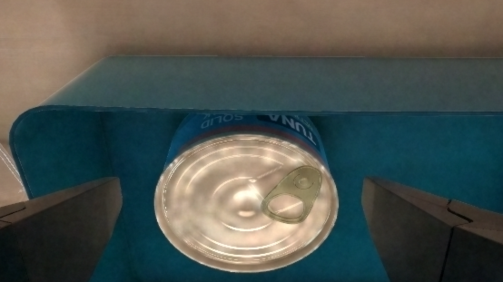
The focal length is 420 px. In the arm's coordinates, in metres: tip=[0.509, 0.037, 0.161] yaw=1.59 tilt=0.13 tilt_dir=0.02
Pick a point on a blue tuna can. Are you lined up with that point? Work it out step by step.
Blue tuna can: at (255, 193)
Where the gripper would land: (244, 77)
Offset right in the picture ~ 0.005 m
Offset up in the picture ~ -0.041 m
Picture right, in the arm's axes = (cos(yaw), sin(yaw)) = (cos(1.59), sin(1.59)) = (-0.019, 1.000)
Picture up, in the arm's axes = (-sin(yaw), cos(yaw)) = (-1.000, -0.019)
Move = offset right * picture right + offset up * picture up = 0.005 * (-0.019, 1.000) + (-0.041) * (-1.000, -0.019) = (0.041, 0.006) m
Goal = tip + move = (0.509, 0.037) + (0.041, 0.006) = (0.550, 0.043) m
Distance to move = sqrt(0.041**2 + 0.006**2) = 0.041 m
Lined up (within 0.02 m)? 0.041 >= 0.02, so no
